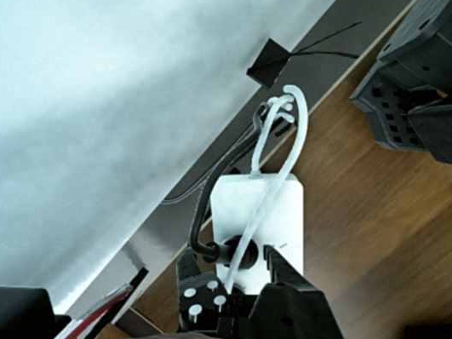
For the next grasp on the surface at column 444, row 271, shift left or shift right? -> Right.
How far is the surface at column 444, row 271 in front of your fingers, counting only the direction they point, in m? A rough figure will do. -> ~0.03 metres.
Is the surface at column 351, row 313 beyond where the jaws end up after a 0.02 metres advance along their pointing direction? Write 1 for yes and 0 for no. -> 1
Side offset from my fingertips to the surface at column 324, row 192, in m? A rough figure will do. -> 0.07 metres to the right.
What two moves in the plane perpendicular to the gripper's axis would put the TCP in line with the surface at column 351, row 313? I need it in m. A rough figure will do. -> 0.11 metres to the right, 0.10 metres down.
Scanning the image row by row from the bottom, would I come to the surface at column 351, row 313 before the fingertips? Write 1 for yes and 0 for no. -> 1.
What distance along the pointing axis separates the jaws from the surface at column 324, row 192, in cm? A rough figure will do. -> ~3 centimetres.
